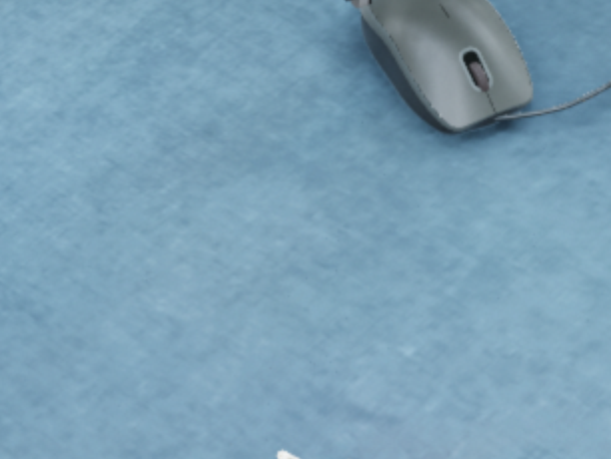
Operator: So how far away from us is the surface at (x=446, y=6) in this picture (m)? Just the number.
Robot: 1.39
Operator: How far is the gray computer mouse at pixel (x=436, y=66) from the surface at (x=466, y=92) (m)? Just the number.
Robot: 0.02
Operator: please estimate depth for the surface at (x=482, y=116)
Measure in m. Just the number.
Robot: 1.37
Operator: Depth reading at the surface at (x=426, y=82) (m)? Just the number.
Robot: 1.37
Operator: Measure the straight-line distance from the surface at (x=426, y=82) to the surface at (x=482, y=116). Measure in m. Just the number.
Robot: 0.03
